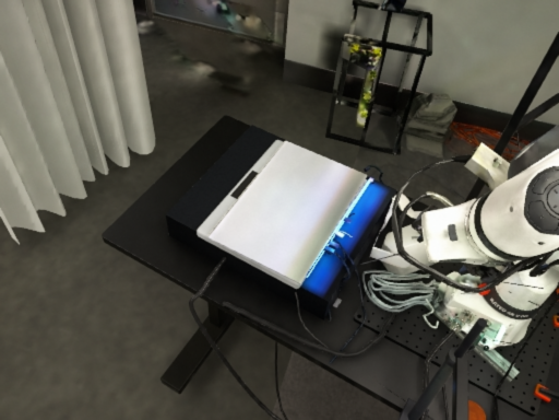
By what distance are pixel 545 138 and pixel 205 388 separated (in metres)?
1.73

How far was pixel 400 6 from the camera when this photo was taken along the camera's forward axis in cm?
254.1

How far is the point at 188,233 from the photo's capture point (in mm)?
1408

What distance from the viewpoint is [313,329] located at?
4.339ft

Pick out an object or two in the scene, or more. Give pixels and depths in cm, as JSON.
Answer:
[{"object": "coiled grey cable", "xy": [395, 288], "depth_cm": 136.0}, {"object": "white rectangular panel", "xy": [280, 237], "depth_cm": 131.9}]

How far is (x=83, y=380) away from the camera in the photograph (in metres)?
2.03

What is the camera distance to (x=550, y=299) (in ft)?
4.65

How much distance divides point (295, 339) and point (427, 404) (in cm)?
34.0

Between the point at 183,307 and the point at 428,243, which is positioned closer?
the point at 428,243

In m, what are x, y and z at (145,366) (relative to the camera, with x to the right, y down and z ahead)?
(-0.514, 0.602, 2.078)

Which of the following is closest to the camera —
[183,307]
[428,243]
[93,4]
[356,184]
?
[428,243]

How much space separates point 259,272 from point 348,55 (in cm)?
144.6

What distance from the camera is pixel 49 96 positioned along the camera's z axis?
2052mm

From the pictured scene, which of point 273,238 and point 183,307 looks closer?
point 273,238

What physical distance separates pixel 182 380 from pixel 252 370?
28.3 cm

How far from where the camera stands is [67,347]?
6.924 ft

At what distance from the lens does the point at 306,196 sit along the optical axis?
140.8cm

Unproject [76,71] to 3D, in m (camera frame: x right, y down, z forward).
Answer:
(-0.805, -0.549, 2.147)
